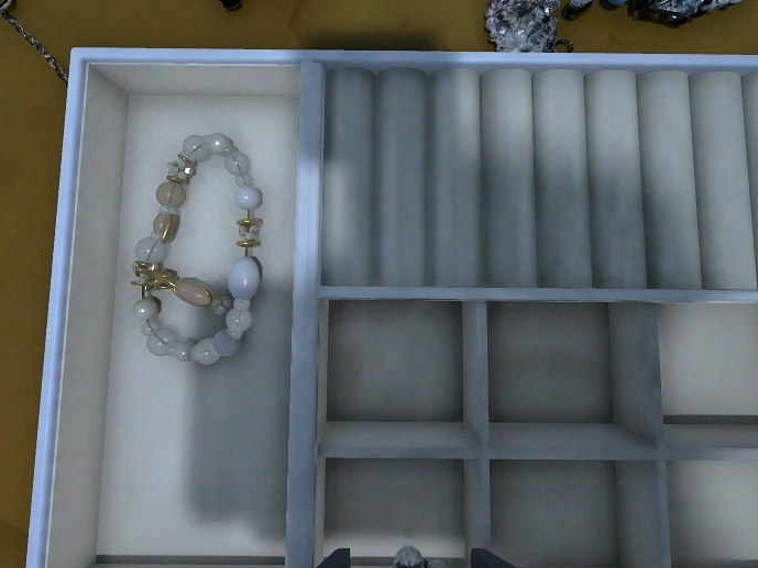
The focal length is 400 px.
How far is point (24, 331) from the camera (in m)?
0.130
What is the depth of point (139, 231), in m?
0.129
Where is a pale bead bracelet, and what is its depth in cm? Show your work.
Position in the image: (167, 344)
Edge pixels: (193, 360), (197, 135)
Apparent span = sqrt((197 - 193)^2 + (360 - 135)^2) = 225 px
True span: about 6.9 cm
Distance = focal length * true span / apparent span = 400 * 6.9 / 225 = 12.3 cm
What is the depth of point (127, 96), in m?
0.132
